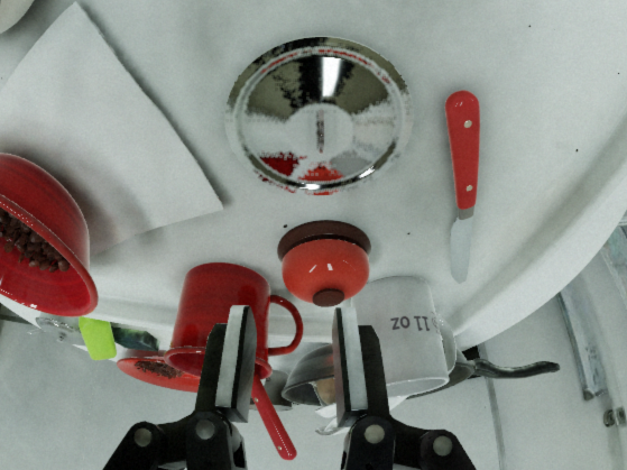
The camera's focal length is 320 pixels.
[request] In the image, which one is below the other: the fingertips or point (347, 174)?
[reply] the fingertips
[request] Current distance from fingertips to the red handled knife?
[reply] 125 mm
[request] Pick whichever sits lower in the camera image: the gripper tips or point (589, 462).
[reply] point (589, 462)
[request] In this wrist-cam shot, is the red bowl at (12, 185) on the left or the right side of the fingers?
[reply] left
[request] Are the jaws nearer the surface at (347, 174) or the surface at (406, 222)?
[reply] the surface at (347, 174)
